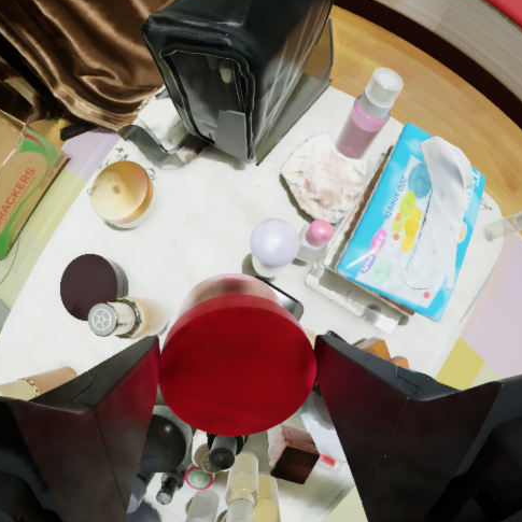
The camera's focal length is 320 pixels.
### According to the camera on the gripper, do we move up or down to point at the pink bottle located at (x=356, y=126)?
up

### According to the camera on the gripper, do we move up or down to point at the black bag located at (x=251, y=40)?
up

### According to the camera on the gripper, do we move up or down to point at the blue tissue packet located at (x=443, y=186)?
up

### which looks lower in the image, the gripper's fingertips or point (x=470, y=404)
point (x=470, y=404)

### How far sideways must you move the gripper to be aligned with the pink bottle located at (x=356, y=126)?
right by 0.124 m

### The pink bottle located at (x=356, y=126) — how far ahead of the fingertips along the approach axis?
0.183 m

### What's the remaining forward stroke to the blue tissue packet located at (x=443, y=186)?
0.137 m

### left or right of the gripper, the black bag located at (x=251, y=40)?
right

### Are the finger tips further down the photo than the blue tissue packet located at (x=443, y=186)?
yes

